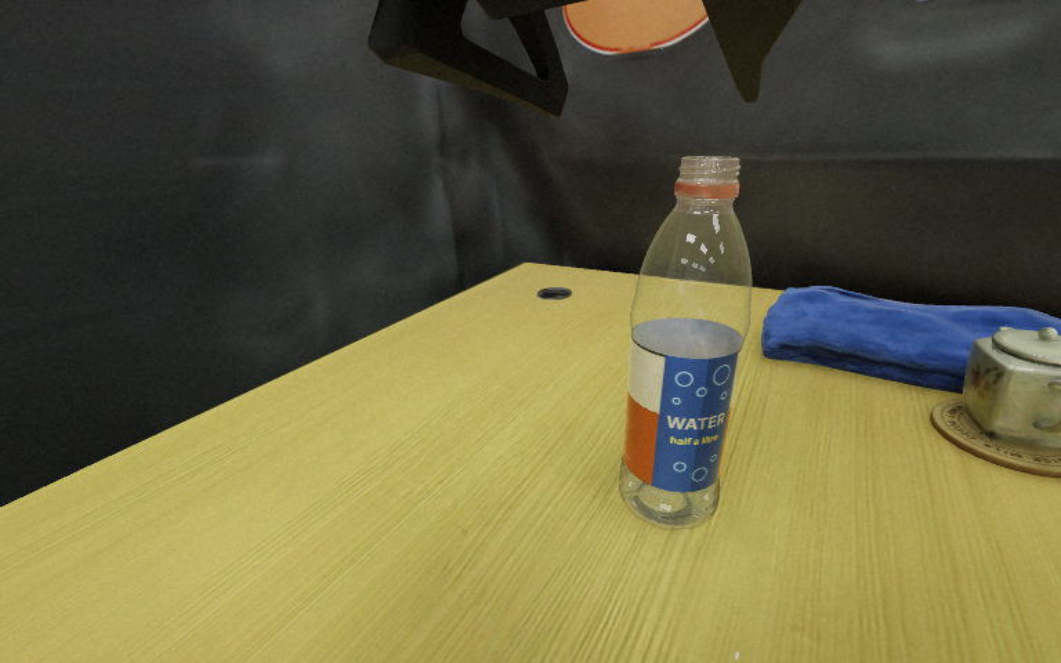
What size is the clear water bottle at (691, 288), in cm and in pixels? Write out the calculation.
Real span ≈ 21.5 cm
Edges: (675, 530), (701, 156)
Span in pixels = √((701 − 675)² + (530 − 156)²) = 375 px
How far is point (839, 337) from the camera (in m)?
0.467
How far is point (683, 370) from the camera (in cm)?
25.1
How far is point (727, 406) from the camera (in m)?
0.268
